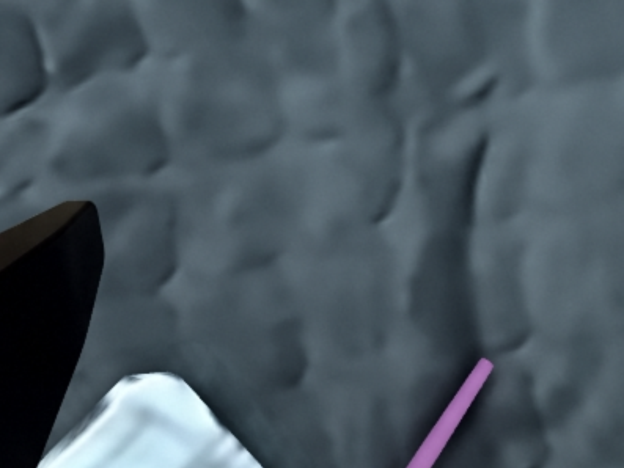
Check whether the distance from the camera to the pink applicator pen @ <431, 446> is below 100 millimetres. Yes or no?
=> no
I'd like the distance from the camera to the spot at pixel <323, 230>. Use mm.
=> 291 millimetres
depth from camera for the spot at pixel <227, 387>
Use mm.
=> 307 millimetres
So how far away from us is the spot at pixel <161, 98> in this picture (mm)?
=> 300 millimetres
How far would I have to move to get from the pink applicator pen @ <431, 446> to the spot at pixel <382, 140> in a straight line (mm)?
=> 115 millimetres
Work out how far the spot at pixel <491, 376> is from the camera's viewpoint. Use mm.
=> 281 millimetres
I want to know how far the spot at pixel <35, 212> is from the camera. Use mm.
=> 309 millimetres
